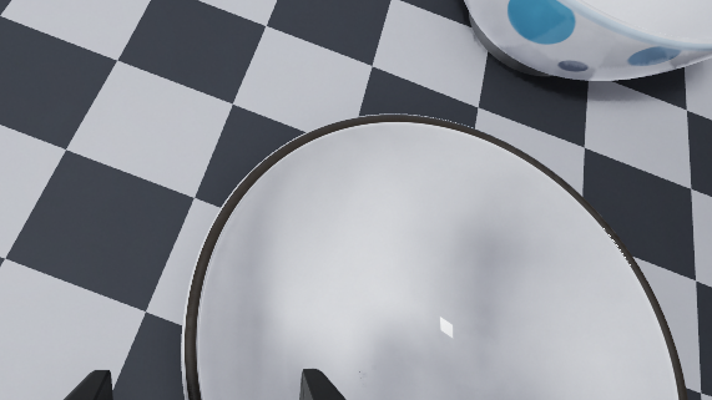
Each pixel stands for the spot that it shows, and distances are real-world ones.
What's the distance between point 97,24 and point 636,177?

around 21.4 centimetres

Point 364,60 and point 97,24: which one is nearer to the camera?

point 97,24

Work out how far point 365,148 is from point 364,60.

around 8.7 centimetres

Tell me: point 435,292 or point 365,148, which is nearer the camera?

point 365,148

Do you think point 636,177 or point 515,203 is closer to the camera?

point 515,203

